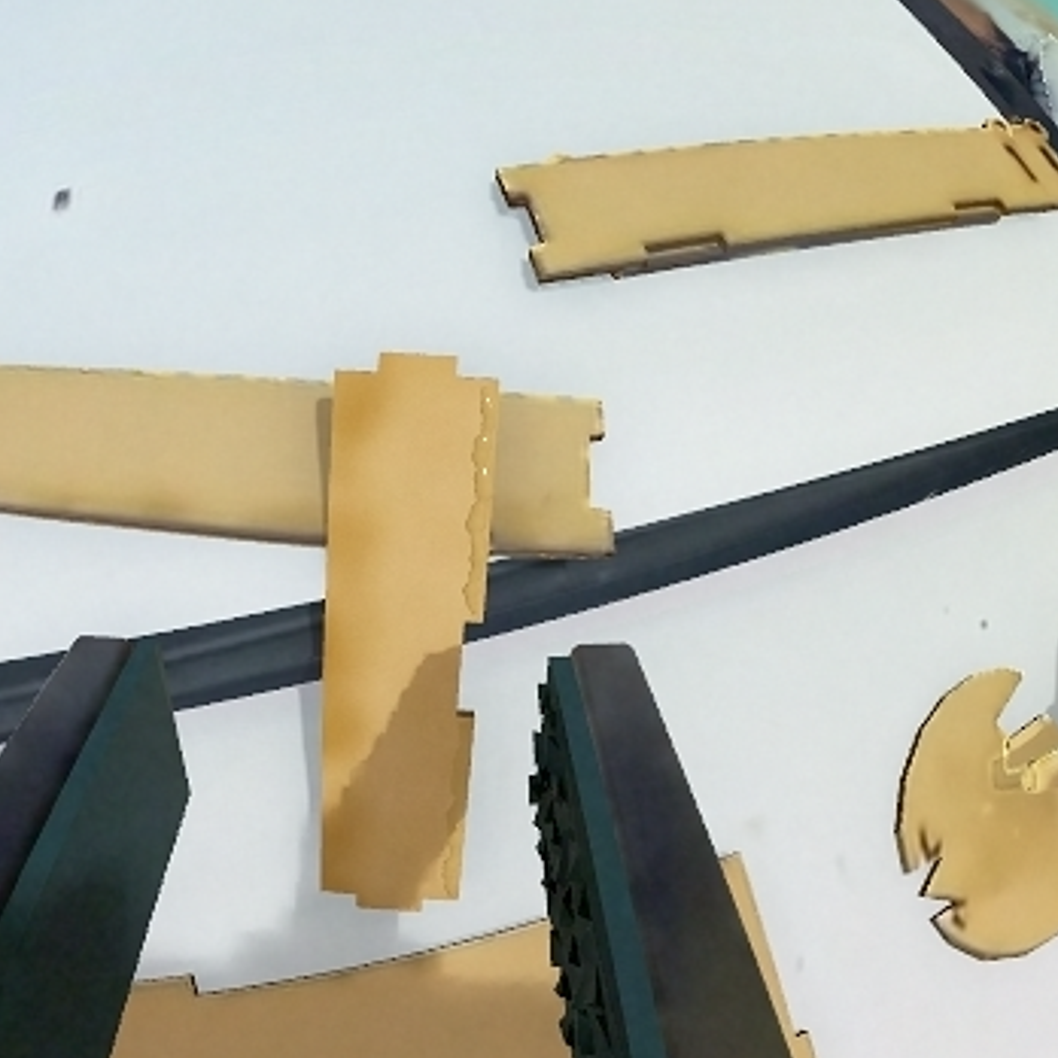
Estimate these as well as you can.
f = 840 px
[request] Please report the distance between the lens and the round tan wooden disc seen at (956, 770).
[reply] 12.2 cm.
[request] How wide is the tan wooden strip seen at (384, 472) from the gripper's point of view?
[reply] 1.8 cm.
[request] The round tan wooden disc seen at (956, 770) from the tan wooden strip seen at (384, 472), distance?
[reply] 11.5 cm.
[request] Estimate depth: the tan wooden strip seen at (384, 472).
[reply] 10.7 cm.
